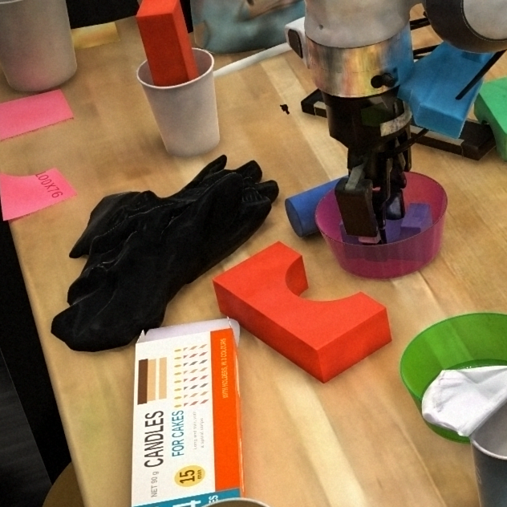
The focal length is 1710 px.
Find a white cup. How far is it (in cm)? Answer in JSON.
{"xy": [196, 102], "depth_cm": 169.5}
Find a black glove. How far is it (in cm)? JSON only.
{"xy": [121, 303], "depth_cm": 149.8}
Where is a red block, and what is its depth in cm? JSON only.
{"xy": [331, 352], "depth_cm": 140.2}
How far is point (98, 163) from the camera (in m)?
1.753
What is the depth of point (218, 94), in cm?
183.2
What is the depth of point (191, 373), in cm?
140.4
